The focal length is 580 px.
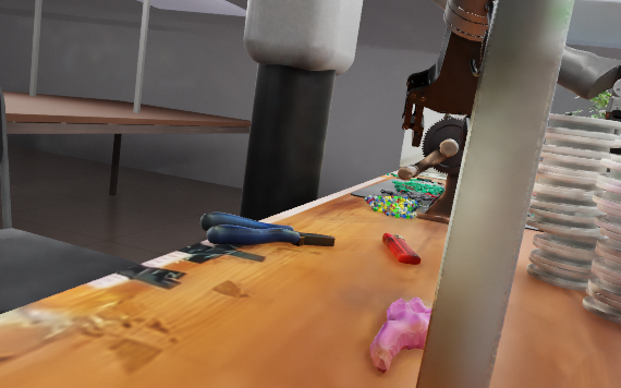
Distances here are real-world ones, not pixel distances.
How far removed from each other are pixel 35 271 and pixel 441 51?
98.4 centimetres

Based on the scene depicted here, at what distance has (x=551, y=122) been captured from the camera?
1.769 ft

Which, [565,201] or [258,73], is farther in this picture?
[258,73]

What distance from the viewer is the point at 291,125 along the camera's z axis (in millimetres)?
919

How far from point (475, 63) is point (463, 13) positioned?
64 millimetres

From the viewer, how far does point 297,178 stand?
0.938m

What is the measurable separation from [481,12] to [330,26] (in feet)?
1.415

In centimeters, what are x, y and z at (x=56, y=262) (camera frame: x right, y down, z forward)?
(-56.0, 15.0, 125.9)

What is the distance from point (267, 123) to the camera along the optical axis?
0.928 m

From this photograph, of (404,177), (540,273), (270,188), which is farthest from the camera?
(270,188)

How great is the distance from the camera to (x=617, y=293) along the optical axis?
0.447 meters

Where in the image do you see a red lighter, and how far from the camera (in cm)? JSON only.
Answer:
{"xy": [397, 241], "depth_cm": 58.3}

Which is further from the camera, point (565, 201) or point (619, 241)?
point (565, 201)

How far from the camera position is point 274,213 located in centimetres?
94.0

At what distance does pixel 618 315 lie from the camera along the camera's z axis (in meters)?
0.450

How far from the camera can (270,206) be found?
0.939m

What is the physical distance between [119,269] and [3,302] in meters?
0.295

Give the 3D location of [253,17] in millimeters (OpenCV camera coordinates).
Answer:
(-88, -268, 891)

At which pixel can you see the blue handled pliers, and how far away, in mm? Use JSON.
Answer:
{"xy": [230, 229], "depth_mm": 501}
